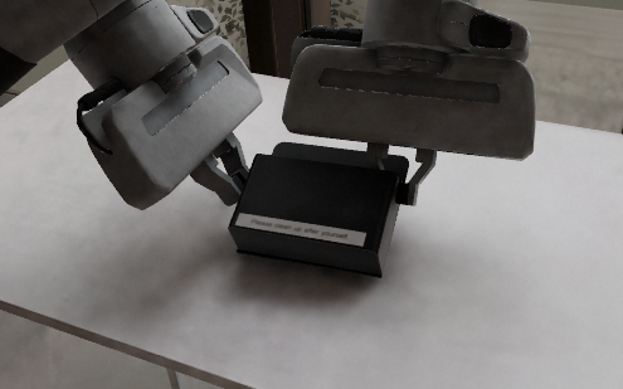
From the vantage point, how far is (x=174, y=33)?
1.854 ft

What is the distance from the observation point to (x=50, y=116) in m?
0.81

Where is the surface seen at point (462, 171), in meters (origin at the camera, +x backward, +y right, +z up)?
(-0.681, 0.140, 0.021)

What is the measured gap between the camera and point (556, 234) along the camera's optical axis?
0.60m

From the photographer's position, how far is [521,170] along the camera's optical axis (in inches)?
26.62

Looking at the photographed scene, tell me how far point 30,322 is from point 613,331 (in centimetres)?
138.4

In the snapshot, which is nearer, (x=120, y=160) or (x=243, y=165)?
(x=120, y=160)

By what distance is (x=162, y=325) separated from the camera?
555 mm

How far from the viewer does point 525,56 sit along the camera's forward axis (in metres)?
0.56

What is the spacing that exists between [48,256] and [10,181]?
0.433 feet

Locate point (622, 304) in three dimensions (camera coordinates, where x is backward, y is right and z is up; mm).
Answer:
(-541, 228, -80)

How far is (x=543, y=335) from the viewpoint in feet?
1.72

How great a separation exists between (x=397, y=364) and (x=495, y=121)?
195 millimetres

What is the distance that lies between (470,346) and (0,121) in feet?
1.88

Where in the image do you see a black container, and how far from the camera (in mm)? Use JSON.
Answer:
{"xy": [310, 198], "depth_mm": 577}

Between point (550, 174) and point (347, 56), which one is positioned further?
point (550, 174)

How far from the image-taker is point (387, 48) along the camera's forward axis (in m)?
0.57

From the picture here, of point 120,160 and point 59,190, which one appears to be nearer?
point 120,160
